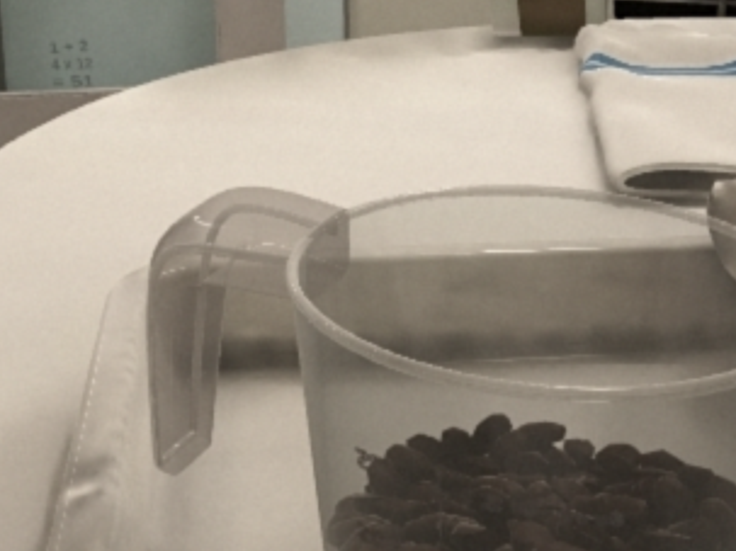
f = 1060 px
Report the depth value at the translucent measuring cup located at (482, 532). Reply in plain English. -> The z-distance from the camera to the translucent measuring cup located at (482, 532) is 151 millimetres.
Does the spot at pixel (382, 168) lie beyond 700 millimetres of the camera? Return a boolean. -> False
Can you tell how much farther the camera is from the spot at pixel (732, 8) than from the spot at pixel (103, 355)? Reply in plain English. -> Along the viewing axis, the spot at pixel (732, 8) lies beyond the spot at pixel (103, 355) by 764 millimetres.
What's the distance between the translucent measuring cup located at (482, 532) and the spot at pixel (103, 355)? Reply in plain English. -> The vector from the translucent measuring cup located at (482, 532) to the spot at pixel (103, 355) has a length of 140 millimetres.
